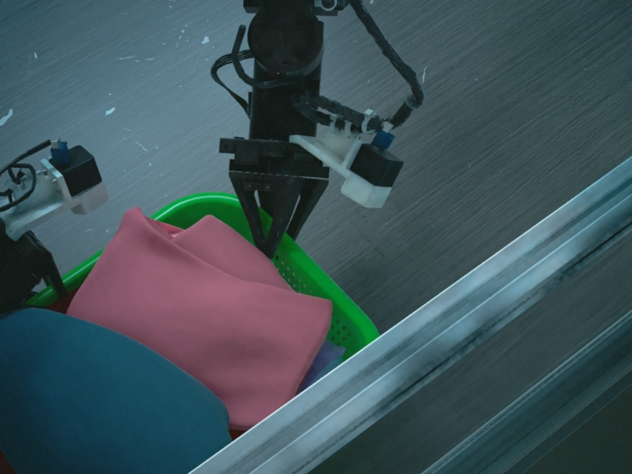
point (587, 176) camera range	1173 mm
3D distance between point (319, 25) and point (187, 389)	302 mm
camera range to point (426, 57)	1247 mm
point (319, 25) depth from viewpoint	902 mm
